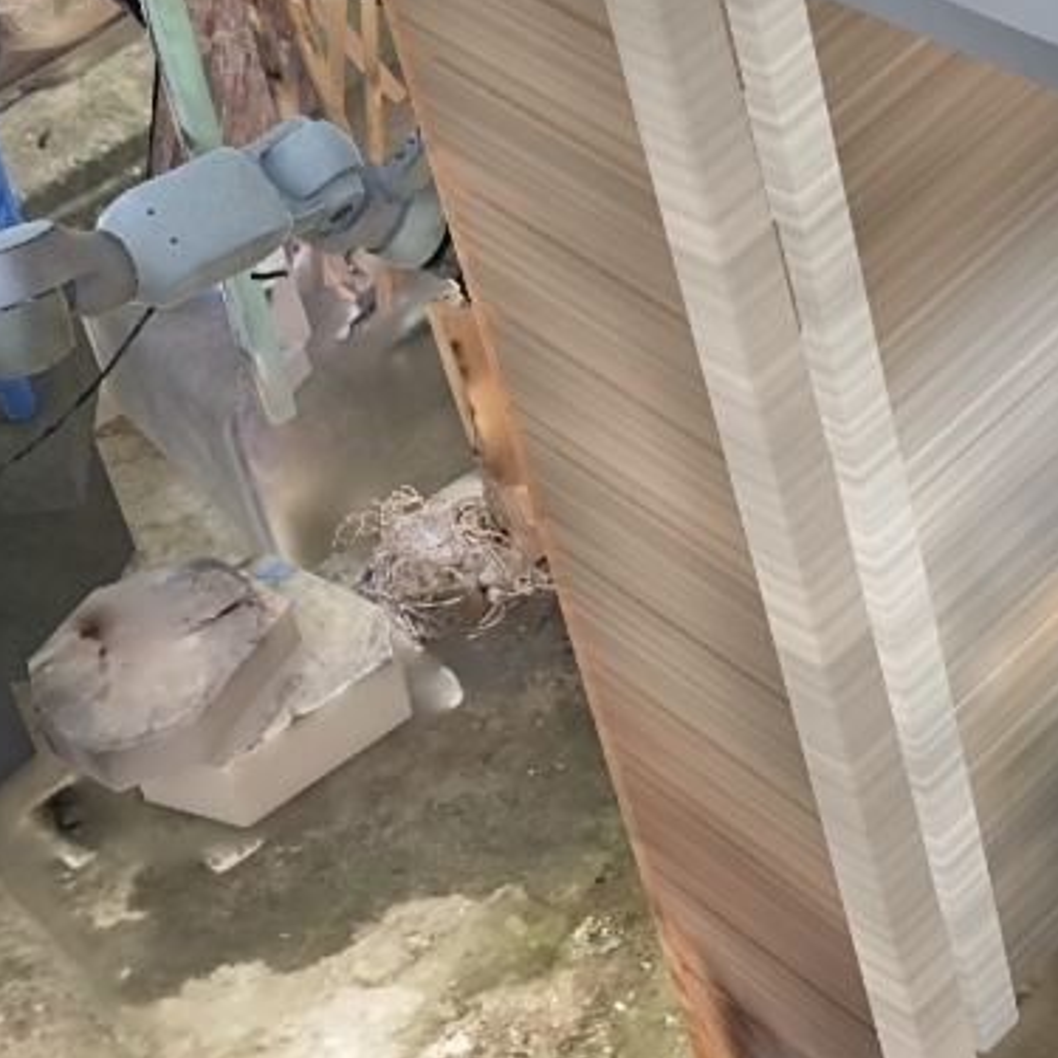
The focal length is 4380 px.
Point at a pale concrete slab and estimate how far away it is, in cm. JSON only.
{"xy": [280, 737], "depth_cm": 419.0}
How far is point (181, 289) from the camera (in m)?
3.800
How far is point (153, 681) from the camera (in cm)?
420.1
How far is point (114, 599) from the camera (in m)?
4.305
